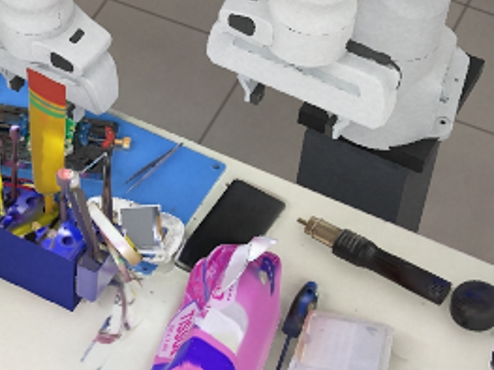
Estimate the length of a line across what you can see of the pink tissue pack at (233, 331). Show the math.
Real span ≈ 12.0 cm
Edge pixels: (176, 312), (270, 344)
Span in the image = √((270 - 176)² + (344 - 312)²) = 99 px
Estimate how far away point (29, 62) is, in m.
2.242
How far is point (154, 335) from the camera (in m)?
2.179
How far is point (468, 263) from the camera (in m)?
2.247
